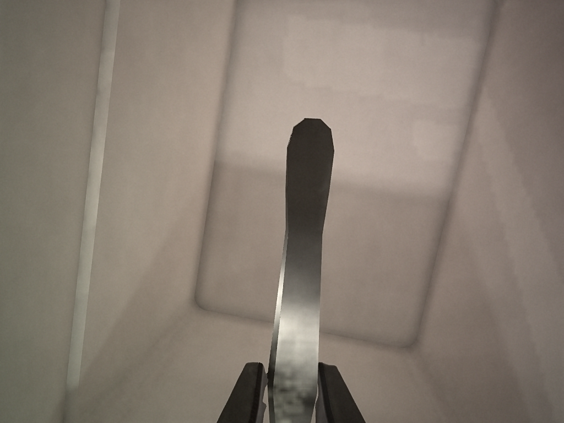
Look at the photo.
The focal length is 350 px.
Straight-line range from the fingertips to the surface at <370, 9>: 24.5 centimetres.
The alignment correction needed for the surface at <502, 14> in the end effector's frame is 13.7 centimetres right and 7.8 centimetres up.
Laterally, the surface at <286, 139> lies away from the gripper tips by 0.4 centimetres left.
